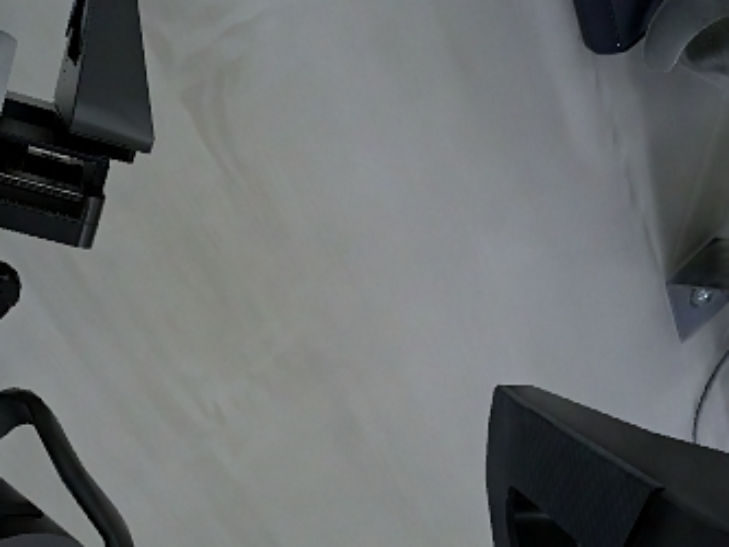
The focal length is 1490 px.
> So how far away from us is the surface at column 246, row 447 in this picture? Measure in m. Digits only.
0.741
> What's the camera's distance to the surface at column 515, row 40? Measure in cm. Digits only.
71.8
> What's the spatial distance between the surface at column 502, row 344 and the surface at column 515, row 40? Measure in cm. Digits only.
19.1
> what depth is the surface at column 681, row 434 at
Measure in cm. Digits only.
101.9
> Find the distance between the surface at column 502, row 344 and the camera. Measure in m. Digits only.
0.836
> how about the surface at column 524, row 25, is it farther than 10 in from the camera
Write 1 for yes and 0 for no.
1
